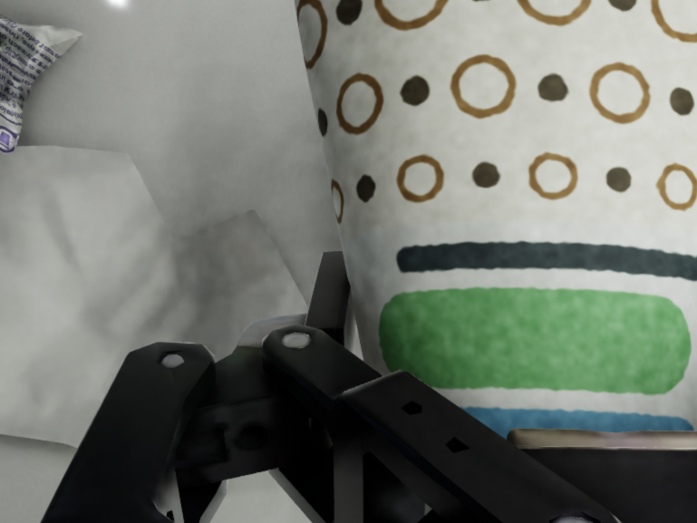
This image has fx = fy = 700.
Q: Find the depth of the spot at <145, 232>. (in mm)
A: It's roughly 231 mm from the lens.
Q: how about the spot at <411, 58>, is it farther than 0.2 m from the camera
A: No
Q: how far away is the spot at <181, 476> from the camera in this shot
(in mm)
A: Its depth is about 113 mm.
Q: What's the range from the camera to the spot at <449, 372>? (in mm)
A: 120 mm.
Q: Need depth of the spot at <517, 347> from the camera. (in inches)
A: 4.6 in from the camera.
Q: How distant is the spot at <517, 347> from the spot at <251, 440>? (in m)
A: That's roughly 0.047 m.
